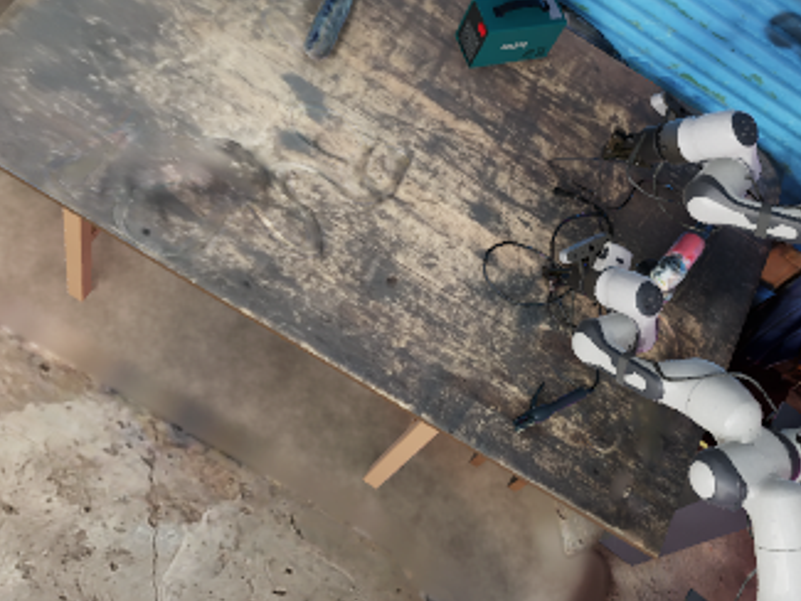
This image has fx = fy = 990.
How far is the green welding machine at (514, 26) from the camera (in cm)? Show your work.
Real size ≈ 27.6 cm
Endpoints: (456, 35), (566, 19)
Size in pixels = √((566 − 456)² + (35 − 19)²) = 111 px
Distance = focal length × real size / size in pixels = 990 × 27.6 / 111 = 246.2 cm
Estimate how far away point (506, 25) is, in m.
2.387
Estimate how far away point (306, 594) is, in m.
2.802
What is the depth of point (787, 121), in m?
2.656
